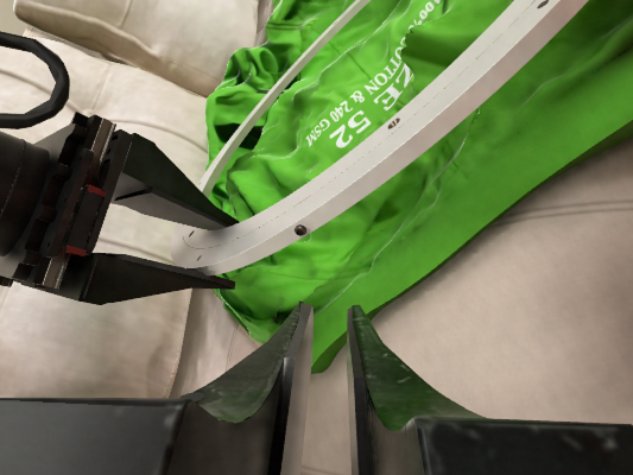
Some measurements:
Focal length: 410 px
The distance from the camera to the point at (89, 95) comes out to 53.7 centimetres.
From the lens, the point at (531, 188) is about 25.4 centimetres away.
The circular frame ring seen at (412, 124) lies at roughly 14.6 centimetres from the camera.
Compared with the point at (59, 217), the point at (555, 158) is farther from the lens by 7.0 centimetres.
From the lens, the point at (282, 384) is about 9.3 centimetres away.
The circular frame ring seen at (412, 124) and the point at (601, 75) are 18.2 centimetres apart.
